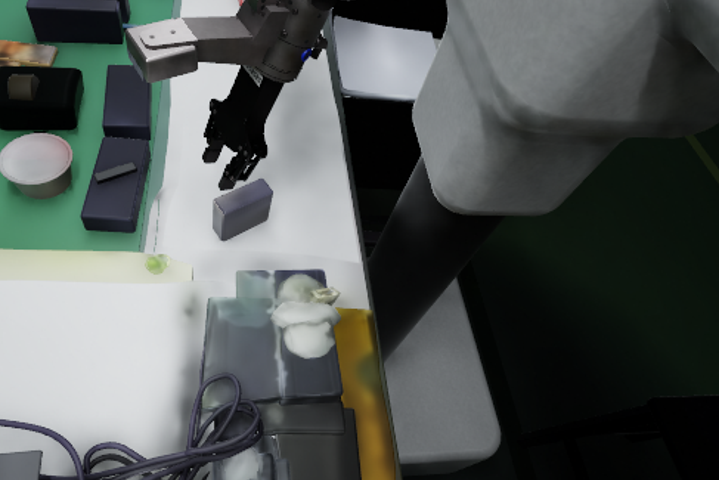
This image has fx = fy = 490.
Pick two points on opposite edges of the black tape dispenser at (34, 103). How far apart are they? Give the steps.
Actual span ≈ 9.6 cm
Edges: (34, 66), (34, 131)
Span in the image = 131 - 66 = 65 px
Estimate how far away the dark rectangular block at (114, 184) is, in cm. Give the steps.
Actual span ≈ 6.6 cm
Edges: (90, 179), (143, 190)
Span in the image = √((143 - 90)² + (190 - 179)²) = 54 px
Distance from the camera = focal length · actual span / span in the image = 490 · 6.6 / 54 = 59.9 cm
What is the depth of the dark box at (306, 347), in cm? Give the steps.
Actual span ≈ 14.5 cm
Edges: (304, 269), (308, 404)
Span in the image = √((308 - 304)² + (404 - 269)²) = 135 px
Distance from the camera = focal length · actual span / span in the image = 490 · 14.5 / 135 = 52.6 cm
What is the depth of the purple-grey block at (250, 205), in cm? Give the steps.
Actual span ≈ 8.4 cm
Edges: (212, 222), (273, 196)
Span in the image = √((273 - 212)² + (222 - 196)²) = 66 px
Distance from the camera = focal length · actual span / span in the image = 490 · 8.4 / 66 = 62.4 cm
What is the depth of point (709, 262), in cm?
173.8
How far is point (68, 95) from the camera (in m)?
0.681
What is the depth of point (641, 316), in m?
1.558
